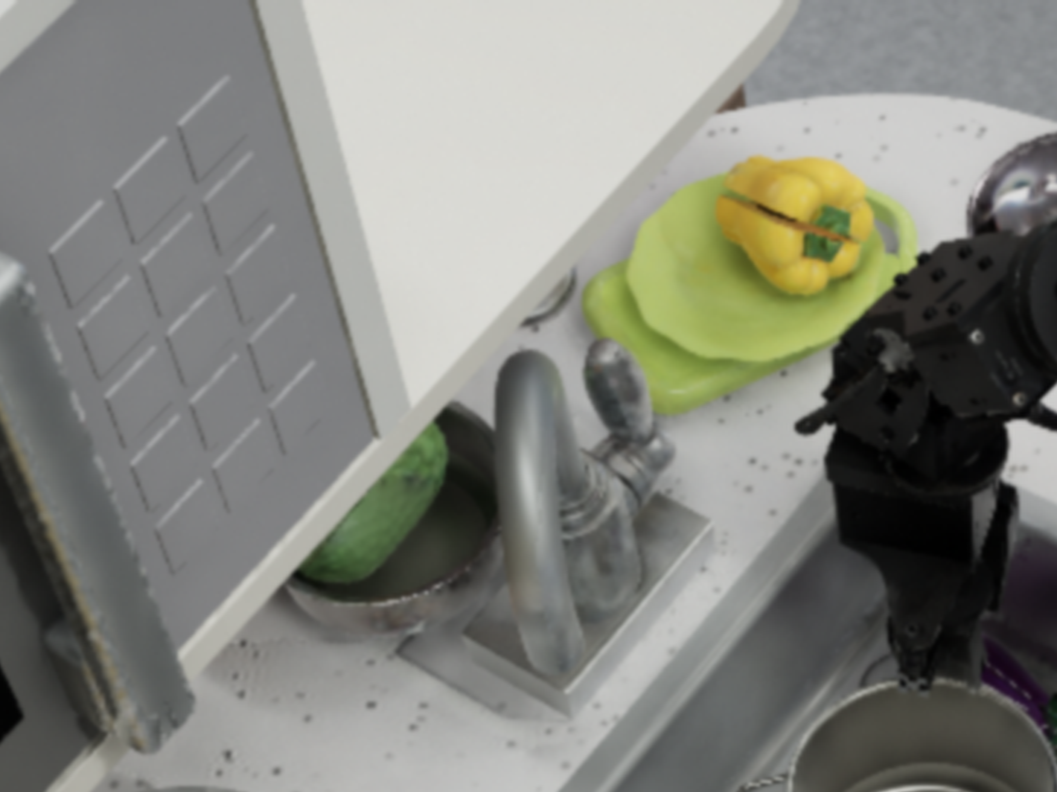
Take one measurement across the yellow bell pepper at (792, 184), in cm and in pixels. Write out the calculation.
Physical span ≈ 5.3 cm
Edge pixels: (734, 168), (870, 207)
Span in pixels = √((870 − 734)² + (207 − 168)²) = 141 px
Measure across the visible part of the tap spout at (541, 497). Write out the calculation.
Physical span ≈ 10.1 cm
Edge pixels: (541, 353), (541, 668)
Span in pixels = 668 − 353 = 315 px
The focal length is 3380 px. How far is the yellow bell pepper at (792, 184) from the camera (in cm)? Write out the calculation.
Depth = focal length × physical span / span in pixels = 3380 × 5.3 / 141 = 127.0 cm
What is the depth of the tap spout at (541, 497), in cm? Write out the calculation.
Depth = focal length × physical span / span in pixels = 3380 × 10.1 / 315 = 108.4 cm
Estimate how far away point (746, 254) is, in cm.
129.4
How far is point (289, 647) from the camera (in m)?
1.237
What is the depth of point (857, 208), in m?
1.261
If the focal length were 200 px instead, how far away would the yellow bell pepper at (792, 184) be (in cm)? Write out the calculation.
Depth = focal length × physical span / span in pixels = 200 × 5.3 / 141 = 7.5 cm
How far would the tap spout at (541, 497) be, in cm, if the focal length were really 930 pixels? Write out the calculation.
Depth = focal length × physical span / span in pixels = 930 × 10.1 / 315 = 29.8 cm
